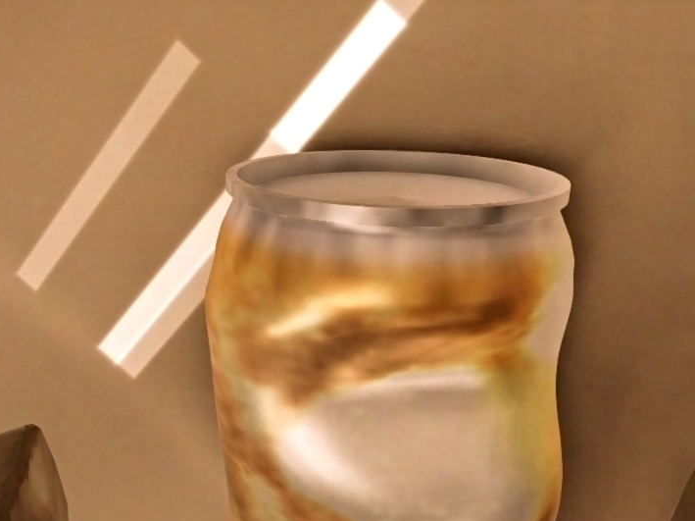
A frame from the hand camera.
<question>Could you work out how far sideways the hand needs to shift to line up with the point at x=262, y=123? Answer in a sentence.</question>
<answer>For the fingers to line up with the point at x=262, y=123, the hand should shift 2.2 cm left.</answer>
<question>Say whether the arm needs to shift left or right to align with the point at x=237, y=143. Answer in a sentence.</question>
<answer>Aligning the TCP with the point at x=237, y=143 requires a shift to the left.</answer>
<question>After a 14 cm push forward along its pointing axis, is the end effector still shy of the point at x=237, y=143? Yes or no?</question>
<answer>No</answer>
